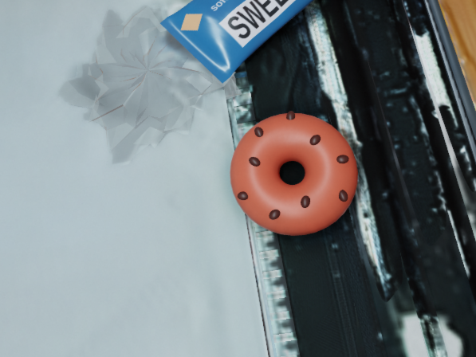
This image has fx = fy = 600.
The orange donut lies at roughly 0.328 meters from the camera.
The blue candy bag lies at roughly 0.364 meters from the camera.
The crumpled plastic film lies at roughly 0.367 meters from the camera.
